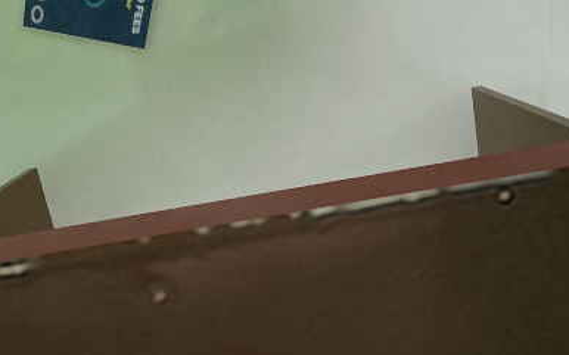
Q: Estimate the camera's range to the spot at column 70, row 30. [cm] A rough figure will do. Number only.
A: 112
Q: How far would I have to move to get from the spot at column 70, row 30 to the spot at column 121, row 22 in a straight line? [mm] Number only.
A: 102
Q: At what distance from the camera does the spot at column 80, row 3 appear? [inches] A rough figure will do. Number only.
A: 44
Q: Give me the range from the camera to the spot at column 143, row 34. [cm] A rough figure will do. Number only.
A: 112
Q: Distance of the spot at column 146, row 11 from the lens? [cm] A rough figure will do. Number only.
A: 111
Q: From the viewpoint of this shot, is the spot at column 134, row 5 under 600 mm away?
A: Nope
